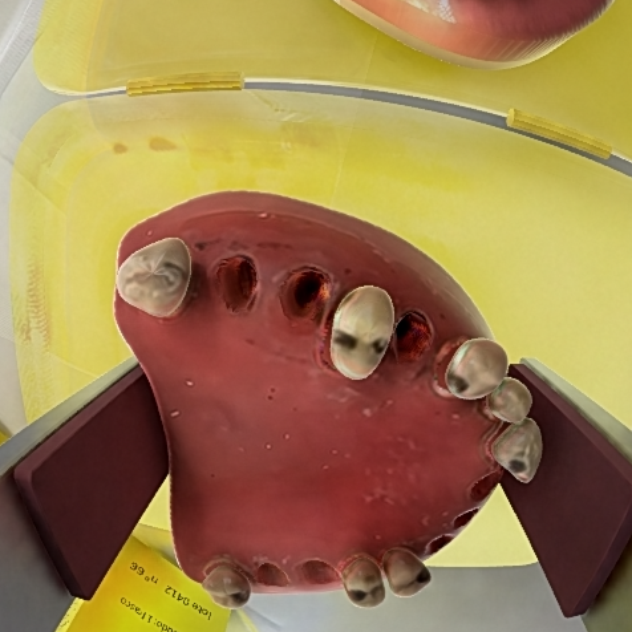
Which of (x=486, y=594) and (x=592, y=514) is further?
(x=486, y=594)

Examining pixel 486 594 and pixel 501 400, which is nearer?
pixel 501 400

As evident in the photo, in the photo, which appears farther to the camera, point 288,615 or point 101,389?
point 288,615

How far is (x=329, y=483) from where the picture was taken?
6.7 cm

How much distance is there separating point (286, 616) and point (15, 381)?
14.0 centimetres

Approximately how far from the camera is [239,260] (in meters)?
0.06

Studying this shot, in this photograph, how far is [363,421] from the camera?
0.199 feet

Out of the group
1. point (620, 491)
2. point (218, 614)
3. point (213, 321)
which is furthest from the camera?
point (218, 614)

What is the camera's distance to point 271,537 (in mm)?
66

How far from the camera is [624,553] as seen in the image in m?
0.03

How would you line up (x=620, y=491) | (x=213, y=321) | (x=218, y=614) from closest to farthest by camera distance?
(x=620, y=491) → (x=213, y=321) → (x=218, y=614)

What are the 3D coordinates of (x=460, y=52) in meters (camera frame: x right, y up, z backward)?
(0.033, 0.061, -0.074)

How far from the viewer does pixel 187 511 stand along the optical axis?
71 millimetres

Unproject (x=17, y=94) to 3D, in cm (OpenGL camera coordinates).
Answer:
(-9.3, 7.3, -8.9)

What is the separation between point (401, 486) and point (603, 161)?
0.334 ft

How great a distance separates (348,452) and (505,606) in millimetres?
139

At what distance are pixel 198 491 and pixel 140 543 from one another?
0.274 feet

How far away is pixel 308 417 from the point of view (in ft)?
0.21

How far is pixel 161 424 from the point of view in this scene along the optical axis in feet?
0.23

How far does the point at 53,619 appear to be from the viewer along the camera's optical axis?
0.03 meters

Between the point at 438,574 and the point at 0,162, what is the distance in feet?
0.69

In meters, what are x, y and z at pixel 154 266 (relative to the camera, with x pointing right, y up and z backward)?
(-0.019, 0.006, -0.045)
